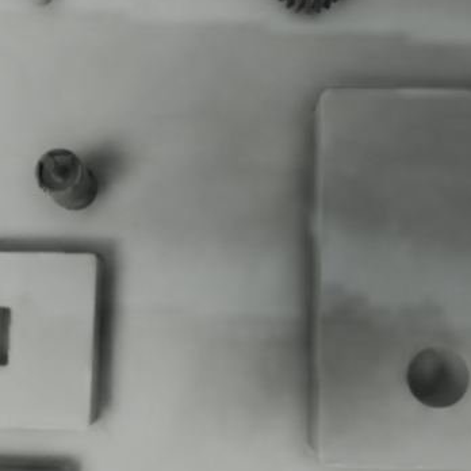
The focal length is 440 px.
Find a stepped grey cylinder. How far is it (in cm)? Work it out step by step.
Pixel: (60, 171)
Edge pixels: (42, 155), (90, 203)
Size in the image = √((90 - 42)² + (203 - 155)²) = 68 px
Actual size ≈ 1.9 cm
Depth = focal length × actual size / size in the image = 440 × 1.9 / 68 = 12.3 cm
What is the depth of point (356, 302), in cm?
12.0
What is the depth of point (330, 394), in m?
0.119
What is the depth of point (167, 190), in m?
0.137
